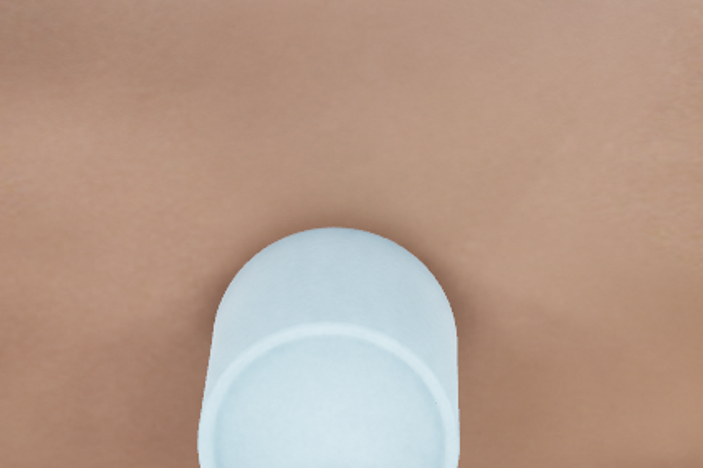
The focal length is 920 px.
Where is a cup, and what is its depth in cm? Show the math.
Pixel: (372, 432)
Endpoints: (203, 396), (458, 396)
Size in the image = 458 - 203 = 255 px
True size ≈ 5.7 cm
Depth = focal length × true size / size in the image = 920 × 5.7 / 255 = 20.6 cm
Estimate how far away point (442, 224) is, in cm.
27.7
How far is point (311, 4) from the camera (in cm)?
26.5
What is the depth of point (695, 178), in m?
0.27
